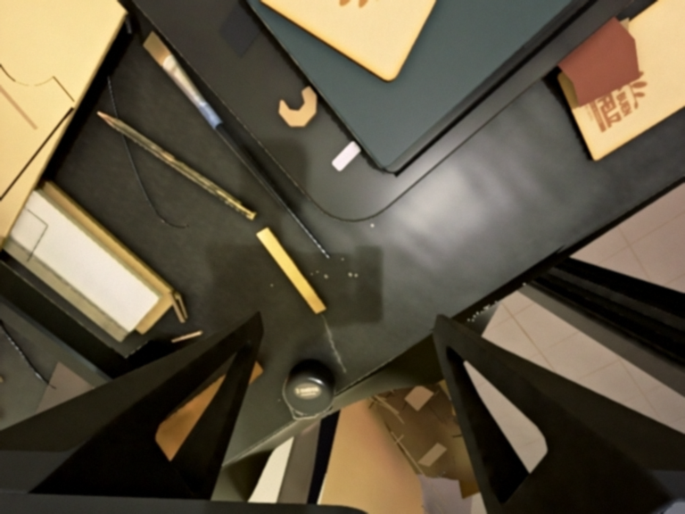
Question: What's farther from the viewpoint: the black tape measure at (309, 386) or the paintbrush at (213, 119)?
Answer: the black tape measure

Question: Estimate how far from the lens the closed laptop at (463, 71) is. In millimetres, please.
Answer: 117 mm

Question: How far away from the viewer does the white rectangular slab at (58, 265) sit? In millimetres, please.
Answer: 197 mm

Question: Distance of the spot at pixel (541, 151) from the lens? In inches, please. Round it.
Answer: 6 in

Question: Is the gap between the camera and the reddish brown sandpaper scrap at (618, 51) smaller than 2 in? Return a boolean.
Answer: false

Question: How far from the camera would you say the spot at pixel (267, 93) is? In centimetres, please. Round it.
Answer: 14 cm

